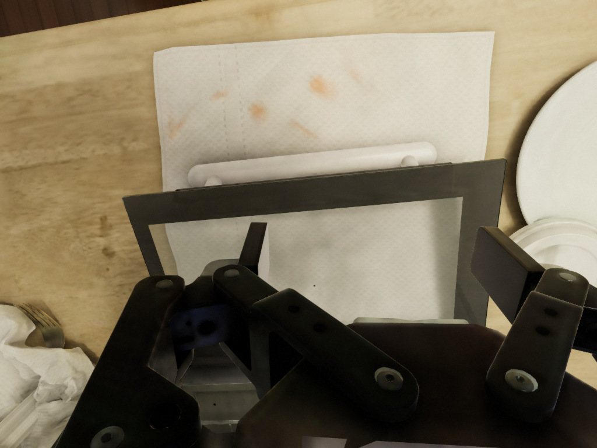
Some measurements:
Query: How far apart are the jaw tips and the fork at 52,335? Answer in metres.
Result: 0.382
Query: From the jaws, how far left or right is pixel 594,371? Answer in metres. Count left as positive.
Result: -0.254
Query: Is the fingertip distance to pixel 133,82 shorter than 0.3 m?
Result: Yes.
Query: Check: pixel 497,39 lies to the left of the end effector?
Result: No.
Query: Along the approach direction, how far must the gripper still advance to reach pixel 497,39? Answer in metres.
Result: 0.170
Query: How far must I push the gripper forward so the fingertips line up with pixel 594,371? Answer in metres.
Result: 0.124
Query: How far vertically does pixel 497,39 sit from the gripper's forward line, in the gripper's own frame? Answer in metres. Positive means down.
Result: -0.087
